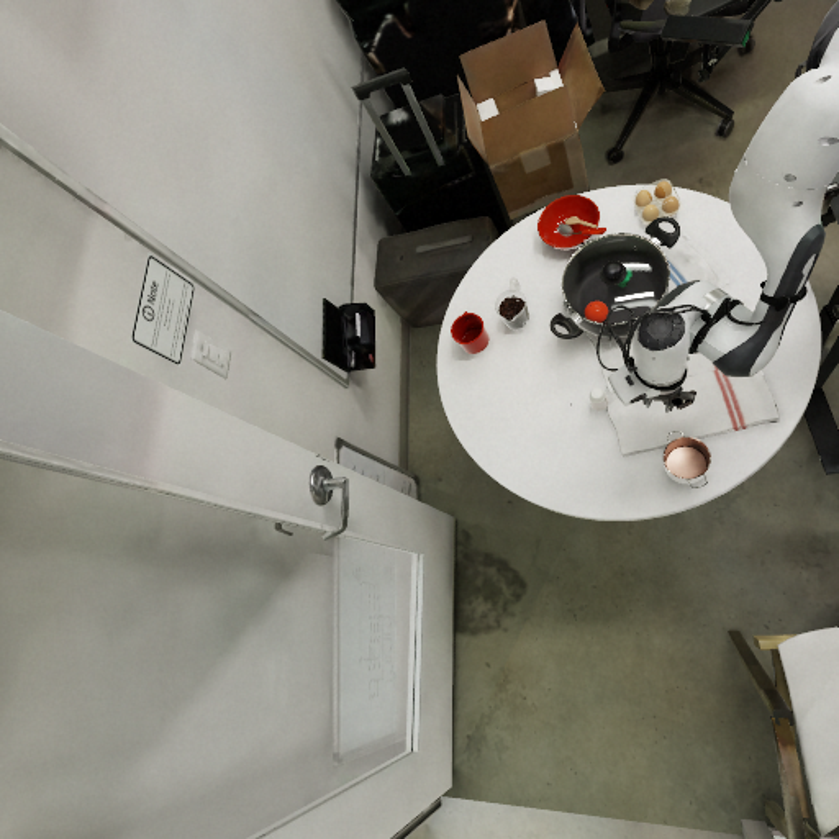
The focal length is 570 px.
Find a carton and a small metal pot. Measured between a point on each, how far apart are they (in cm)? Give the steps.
Carton: pixel (536, 154), depth ~ 165.9 cm
Small metal pot: pixel (693, 461), depth ~ 127.3 cm
Gap in the image plane ~ 90.4 cm
Depth gap = 165.9 - 127.3 = 38.6 cm
Distance = sqrt(gap in the image plane**2 + depth gap**2) = sqrt(90.4**2 + 38.6**2) = 98.3 cm
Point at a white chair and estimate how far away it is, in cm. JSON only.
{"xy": [803, 687], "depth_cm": 132.2}
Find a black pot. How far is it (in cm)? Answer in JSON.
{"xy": [571, 320], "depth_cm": 137.7}
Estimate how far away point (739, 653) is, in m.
1.547
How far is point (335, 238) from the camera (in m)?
1.926
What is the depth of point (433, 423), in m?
2.329
